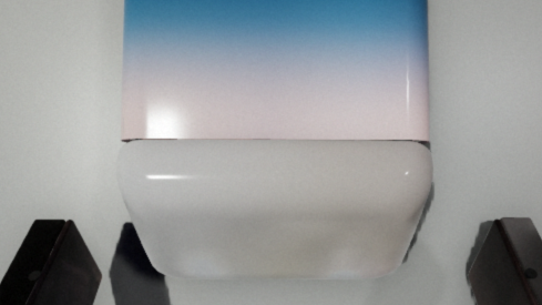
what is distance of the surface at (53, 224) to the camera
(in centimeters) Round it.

approx. 9 cm

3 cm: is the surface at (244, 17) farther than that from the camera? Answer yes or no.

yes

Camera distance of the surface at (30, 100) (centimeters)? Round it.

approx. 12 cm

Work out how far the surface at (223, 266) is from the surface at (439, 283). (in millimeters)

approx. 59 mm

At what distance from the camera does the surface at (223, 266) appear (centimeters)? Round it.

approx. 9 cm

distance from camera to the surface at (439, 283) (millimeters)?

approx. 114 mm

